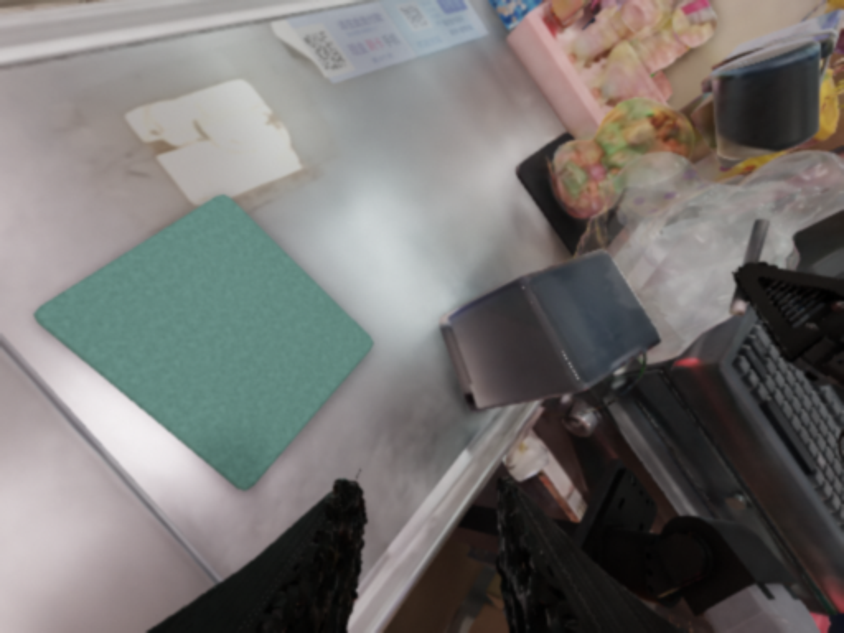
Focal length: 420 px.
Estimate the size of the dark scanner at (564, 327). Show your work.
Physical size ~ 18.5 cm
Edges: (453, 368), (640, 301)
Apparent size = sqrt((640 - 453)**2 + (368 - 301)**2) = 199 px
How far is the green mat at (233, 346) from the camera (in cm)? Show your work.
Physical size ~ 18.2 cm
Edges: (125, 253), (314, 415)
Apparent size = sqrt((314 - 125)**2 + (415 - 253)**2) = 249 px
Depth = focal length * physical size / apparent size = 420 * 18.2 / 249 = 30.7 cm
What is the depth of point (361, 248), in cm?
41.2
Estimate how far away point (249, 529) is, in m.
0.301
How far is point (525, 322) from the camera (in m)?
0.336
